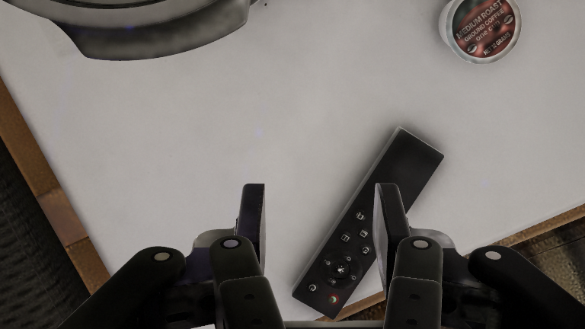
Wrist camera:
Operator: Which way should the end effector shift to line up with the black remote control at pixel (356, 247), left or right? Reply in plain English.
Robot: I'd say right.
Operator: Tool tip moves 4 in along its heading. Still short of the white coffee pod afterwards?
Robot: Yes
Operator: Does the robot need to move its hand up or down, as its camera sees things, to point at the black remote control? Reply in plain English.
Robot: That's a move down.
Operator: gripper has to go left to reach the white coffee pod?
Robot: No
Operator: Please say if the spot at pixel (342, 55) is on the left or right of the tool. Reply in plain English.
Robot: Confirmed: right.
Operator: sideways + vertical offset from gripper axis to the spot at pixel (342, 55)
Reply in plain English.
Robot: You'd move 1.1 in to the right and 0.9 in down.
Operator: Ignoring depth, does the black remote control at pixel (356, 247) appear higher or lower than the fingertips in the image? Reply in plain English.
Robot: The black remote control at pixel (356, 247) is lower in the image.
